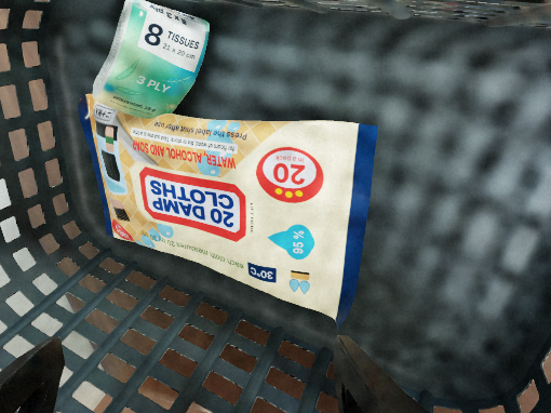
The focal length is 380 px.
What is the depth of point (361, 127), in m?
0.197
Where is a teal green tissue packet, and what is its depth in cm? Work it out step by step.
Position in the image: (134, 74)
Edge pixels: (131, 115), (172, 9)
Apparent size = √((172 − 131)² + (115 − 9)²) = 114 px
Actual size ≈ 7.1 cm
Distance from the camera = focal length × actual size ÷ apparent size = 380 × 7.1 ÷ 114 = 23.7 cm
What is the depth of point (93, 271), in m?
0.335
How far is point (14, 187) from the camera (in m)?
0.301
